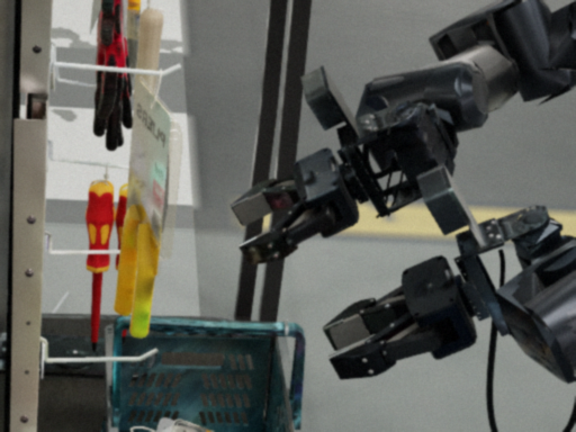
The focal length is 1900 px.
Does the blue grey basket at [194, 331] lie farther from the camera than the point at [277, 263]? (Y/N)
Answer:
N.
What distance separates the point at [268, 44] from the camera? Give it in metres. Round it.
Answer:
3.4m.
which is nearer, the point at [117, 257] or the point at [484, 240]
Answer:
The point at [484, 240].
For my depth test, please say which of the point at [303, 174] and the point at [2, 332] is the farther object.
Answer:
The point at [2, 332].
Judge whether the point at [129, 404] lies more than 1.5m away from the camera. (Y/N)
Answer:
Y.
